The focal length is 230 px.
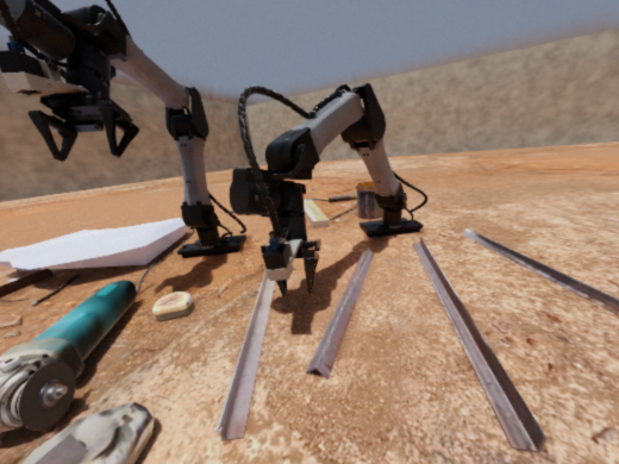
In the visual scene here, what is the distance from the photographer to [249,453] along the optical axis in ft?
0.761

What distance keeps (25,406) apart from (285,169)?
1.406 feet

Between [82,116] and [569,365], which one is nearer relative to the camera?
[569,365]

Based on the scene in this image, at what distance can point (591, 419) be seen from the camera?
0.216 metres

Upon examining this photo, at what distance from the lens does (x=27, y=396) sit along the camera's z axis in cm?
26.4

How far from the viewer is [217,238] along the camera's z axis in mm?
767

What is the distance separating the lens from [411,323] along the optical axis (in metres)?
0.378

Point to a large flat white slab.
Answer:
(125, 250)

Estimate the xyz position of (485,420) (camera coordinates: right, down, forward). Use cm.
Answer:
(19.4, 20.9, 22.9)

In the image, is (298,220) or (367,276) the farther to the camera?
(367,276)

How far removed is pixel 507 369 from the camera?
0.279m

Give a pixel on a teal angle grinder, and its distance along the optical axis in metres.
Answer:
[17,388], 0.274 metres

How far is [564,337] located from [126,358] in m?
0.687

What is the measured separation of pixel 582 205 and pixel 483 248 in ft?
2.226

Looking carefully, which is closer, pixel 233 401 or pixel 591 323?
pixel 233 401

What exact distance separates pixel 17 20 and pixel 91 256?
1.660 feet

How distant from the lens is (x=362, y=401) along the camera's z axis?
266 millimetres

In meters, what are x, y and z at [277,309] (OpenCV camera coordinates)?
(-0.060, 0.161, 0.455)

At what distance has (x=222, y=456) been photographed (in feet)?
0.766
